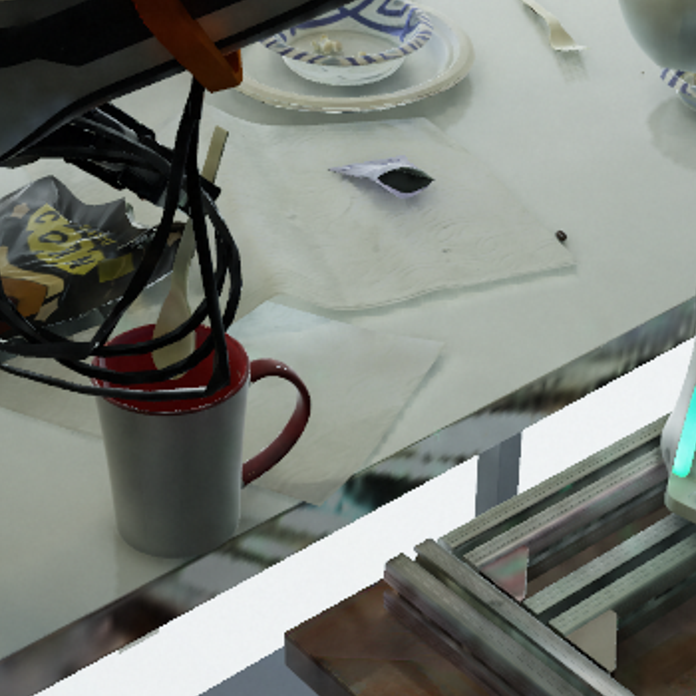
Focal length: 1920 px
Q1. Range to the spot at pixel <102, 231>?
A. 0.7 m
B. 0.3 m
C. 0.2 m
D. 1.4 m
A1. D

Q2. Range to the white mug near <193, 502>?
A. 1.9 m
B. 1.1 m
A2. B

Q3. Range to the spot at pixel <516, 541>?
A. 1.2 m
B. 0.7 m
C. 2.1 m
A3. A

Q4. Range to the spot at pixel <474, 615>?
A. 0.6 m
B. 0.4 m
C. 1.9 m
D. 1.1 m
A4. D

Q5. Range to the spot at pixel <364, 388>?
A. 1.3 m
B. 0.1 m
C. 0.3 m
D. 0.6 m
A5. A

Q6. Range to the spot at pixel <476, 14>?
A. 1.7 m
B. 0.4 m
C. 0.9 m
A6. A

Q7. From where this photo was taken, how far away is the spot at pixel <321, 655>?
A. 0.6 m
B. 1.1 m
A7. B

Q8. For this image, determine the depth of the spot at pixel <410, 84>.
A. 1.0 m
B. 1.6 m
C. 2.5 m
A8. B

